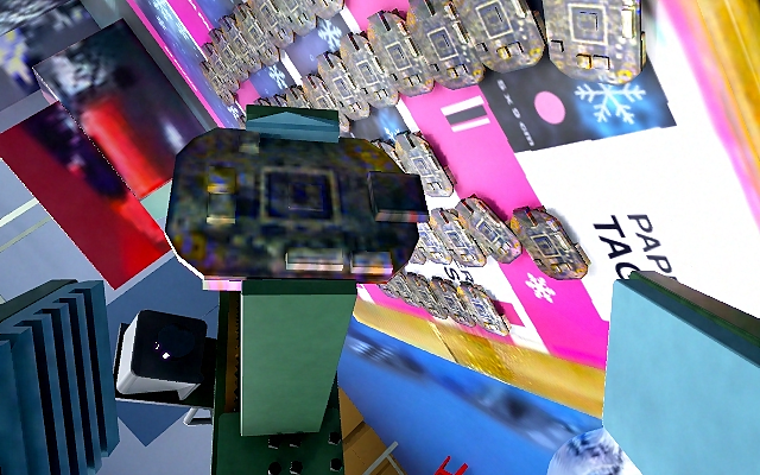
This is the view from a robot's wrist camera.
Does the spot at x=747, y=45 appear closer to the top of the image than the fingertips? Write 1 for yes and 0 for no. 1
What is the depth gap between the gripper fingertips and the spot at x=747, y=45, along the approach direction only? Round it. about 15 cm
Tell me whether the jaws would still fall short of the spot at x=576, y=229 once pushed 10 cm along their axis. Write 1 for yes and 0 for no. 1
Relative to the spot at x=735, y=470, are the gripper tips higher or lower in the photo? higher
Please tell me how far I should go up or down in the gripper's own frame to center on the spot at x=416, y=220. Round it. up 1 cm
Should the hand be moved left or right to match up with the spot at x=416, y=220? right
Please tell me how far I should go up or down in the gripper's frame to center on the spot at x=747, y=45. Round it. up 6 cm
